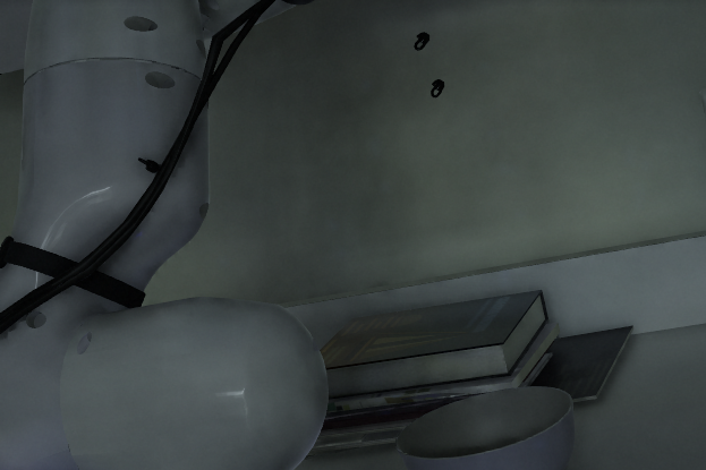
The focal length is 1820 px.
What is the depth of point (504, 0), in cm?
203.2
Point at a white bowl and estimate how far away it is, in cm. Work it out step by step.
Position in the image: (501, 438)
Edges: (396, 437), (574, 437)
Span in the image = 574 - 396 = 178 px
Actual span ≈ 17.5 cm
Distance = focal length * actual span / span in the image = 1820 * 17.5 / 178 = 178.9 cm
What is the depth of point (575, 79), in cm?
203.5
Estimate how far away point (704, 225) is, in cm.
204.1
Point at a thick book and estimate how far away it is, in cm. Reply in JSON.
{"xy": [364, 358], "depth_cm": 197.5}
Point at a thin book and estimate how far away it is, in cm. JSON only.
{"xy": [532, 353], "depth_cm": 197.8}
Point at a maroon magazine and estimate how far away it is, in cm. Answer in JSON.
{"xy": [380, 419], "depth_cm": 193.3}
